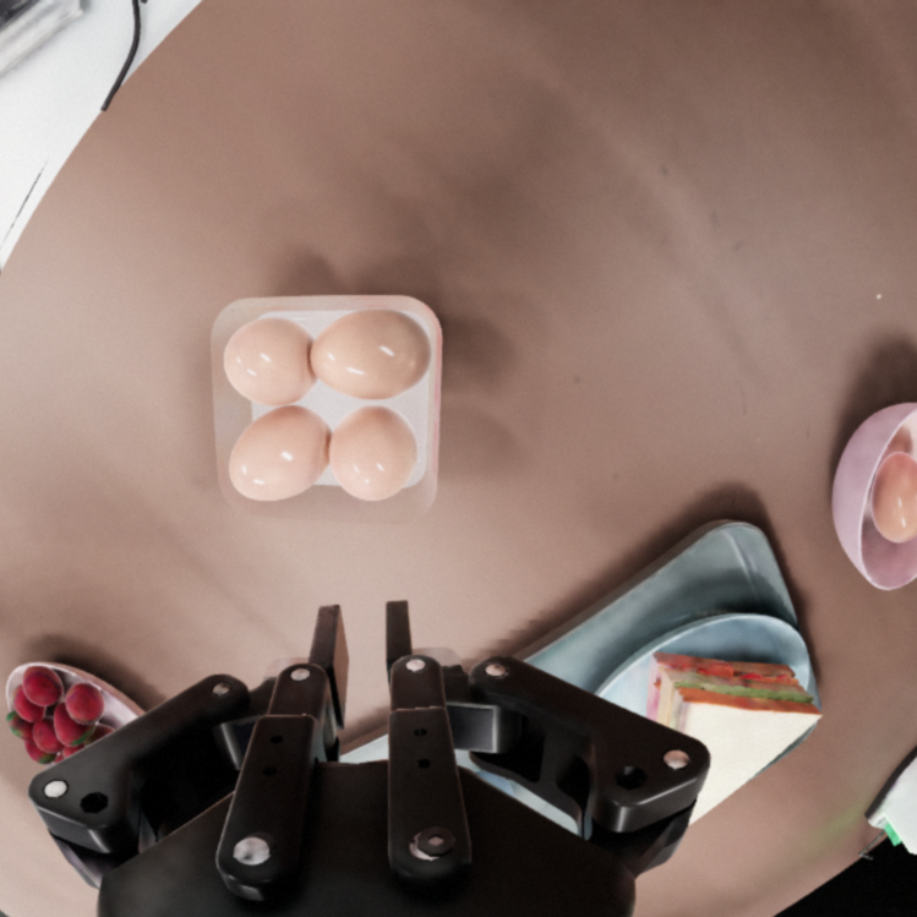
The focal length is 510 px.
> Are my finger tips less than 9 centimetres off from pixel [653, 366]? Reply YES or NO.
NO.
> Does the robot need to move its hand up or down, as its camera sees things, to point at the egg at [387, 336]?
Up.
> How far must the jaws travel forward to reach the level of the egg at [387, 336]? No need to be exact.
5 centimetres.
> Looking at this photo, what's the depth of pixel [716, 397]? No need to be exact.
23 centimetres.
